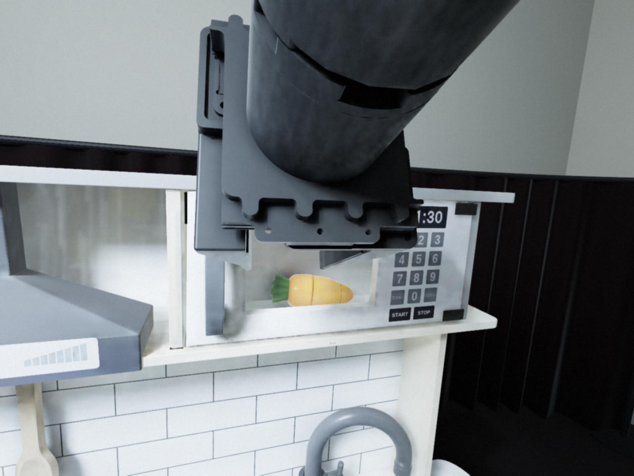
The nearer to the camera, of the point at (74, 137) and the tap spout at (381, 418), is the tap spout at (381, 418).
Along the depth axis, the point at (227, 18) lies beyond the point at (276, 107) by 132.8 centimetres.
The straight-line distance between the point at (77, 136) and the tap spout at (381, 418) is 154.4 centimetres.
